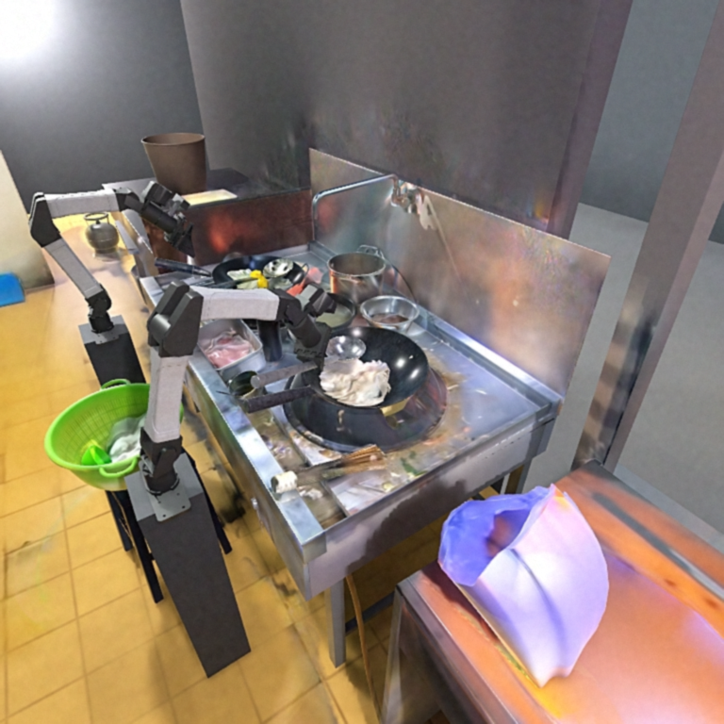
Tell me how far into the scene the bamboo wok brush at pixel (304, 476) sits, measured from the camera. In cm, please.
The depth is 107 centimetres.
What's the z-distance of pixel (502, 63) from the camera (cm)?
Approximately 131 centimetres.
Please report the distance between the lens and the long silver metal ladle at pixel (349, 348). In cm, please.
I'd estimate 144 centimetres.
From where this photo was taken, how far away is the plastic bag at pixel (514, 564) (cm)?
Approximately 62 centimetres.
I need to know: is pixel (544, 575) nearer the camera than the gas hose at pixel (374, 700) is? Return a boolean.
true
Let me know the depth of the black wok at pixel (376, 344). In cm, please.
Its depth is about 150 centimetres.
